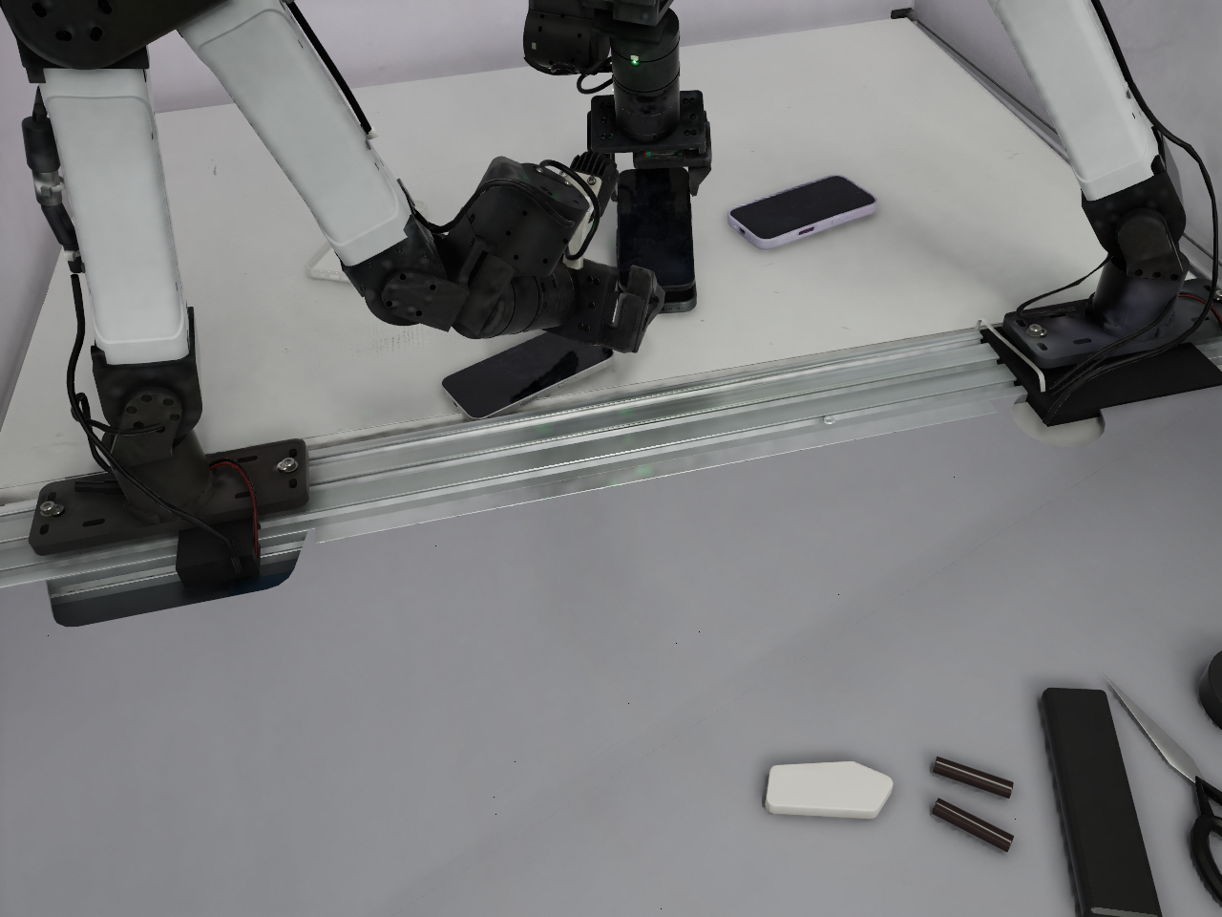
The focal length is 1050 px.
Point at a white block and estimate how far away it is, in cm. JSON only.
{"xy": [805, 786], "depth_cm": 61.2}
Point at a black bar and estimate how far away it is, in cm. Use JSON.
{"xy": [1097, 811], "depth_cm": 58.8}
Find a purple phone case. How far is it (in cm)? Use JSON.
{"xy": [775, 240], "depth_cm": 106.3}
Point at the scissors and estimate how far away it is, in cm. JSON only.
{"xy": [1180, 755], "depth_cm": 62.1}
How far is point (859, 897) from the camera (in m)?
0.574
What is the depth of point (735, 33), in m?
1.501
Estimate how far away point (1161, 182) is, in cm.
79.2
